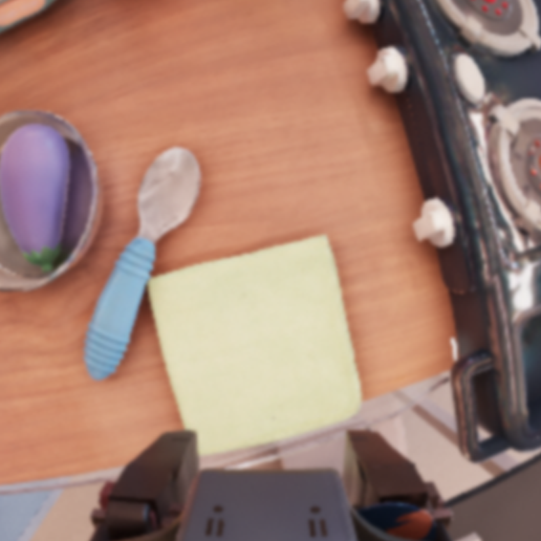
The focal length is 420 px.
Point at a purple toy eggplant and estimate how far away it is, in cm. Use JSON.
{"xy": [30, 162], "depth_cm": 17.5}
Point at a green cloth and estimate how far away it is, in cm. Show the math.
Location: (254, 380)
Edges: (236, 256), (279, 440)
Span in pixels = √((279 − 236)² + (440 − 256)²) = 189 px
Actual span ≈ 10.7 cm
Distance = focal length × actual span ÷ span in pixels = 420 × 10.7 ÷ 189 = 23.8 cm
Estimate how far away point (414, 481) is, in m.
0.101
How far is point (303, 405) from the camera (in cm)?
22.9
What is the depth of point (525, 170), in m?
0.196
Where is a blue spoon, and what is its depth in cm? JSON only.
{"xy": [170, 172], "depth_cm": 21.7}
